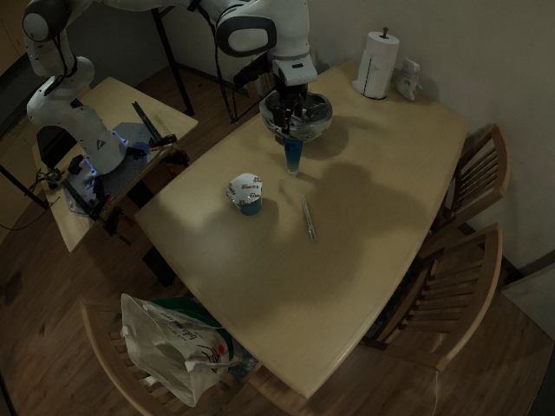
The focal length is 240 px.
Q: Determine whether the white paper towel roll near 375,51 is positioned farther from the camera than the tote bag near 182,349. Return JSON.
A: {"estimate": true}
Q: Determine whether pixel 205,117 is positioned farther from the camera than the white packet near 408,78. Return JSON.
A: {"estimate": true}
Q: Determine whether the wooden chair near 132,391 is positioned farther from the camera than the blue tube near 293,165. Return JSON.
A: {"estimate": false}
Q: Determine whether pixel 190,314 is positioned farther from the camera than pixel 373,86. Return JSON.
A: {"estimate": false}
Q: Determine whether pixel 223,261 is positioned farther from the camera than pixel 142,185. Return JSON.
A: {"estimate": false}
Q: Determine whether pixel 463,314 is positioned farther from the camera than pixel 56,204. Return JSON.
A: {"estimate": false}
